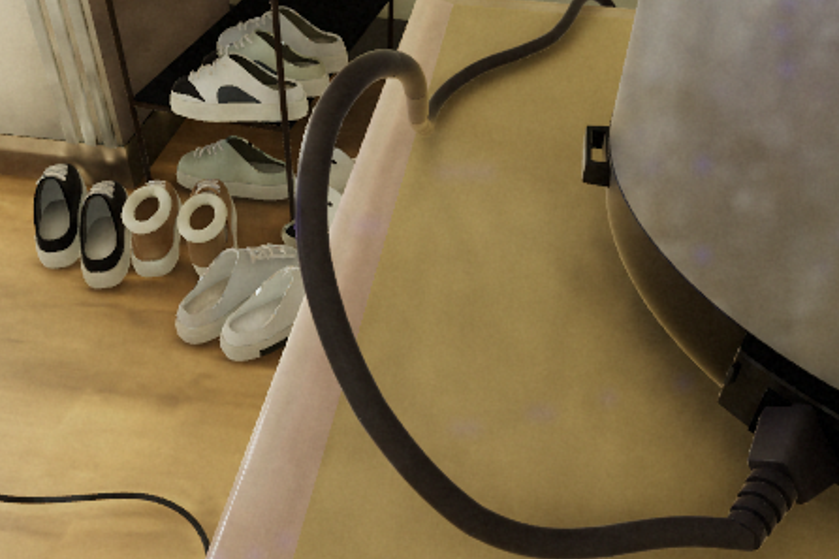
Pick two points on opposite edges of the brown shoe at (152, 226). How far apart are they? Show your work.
True size ≈ 17.2 cm
Endpoints: (152, 181), (152, 276)
Apparent size = 276 - 181 = 95 px
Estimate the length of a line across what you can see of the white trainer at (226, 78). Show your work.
True size ≈ 11.9 cm
Endpoints: (226, 53), (226, 121)
Apparent size = 121 - 53 = 68 px
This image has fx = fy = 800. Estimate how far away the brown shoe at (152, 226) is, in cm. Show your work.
Depth = focal length * true size / apparent size = 800 * 17.2 / 95 = 144.8 cm
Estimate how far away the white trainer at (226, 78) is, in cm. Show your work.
Depth = focal length * true size / apparent size = 800 * 11.9 / 68 = 140.0 cm
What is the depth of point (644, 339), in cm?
28.2
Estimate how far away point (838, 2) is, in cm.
16.8
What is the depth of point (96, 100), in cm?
151.1
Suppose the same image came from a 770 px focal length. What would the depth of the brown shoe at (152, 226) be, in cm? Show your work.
Depth = focal length * true size / apparent size = 770 * 17.2 / 95 = 139.4 cm
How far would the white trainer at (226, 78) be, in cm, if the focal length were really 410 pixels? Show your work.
Depth = focal length * true size / apparent size = 410 * 11.9 / 68 = 71.8 cm
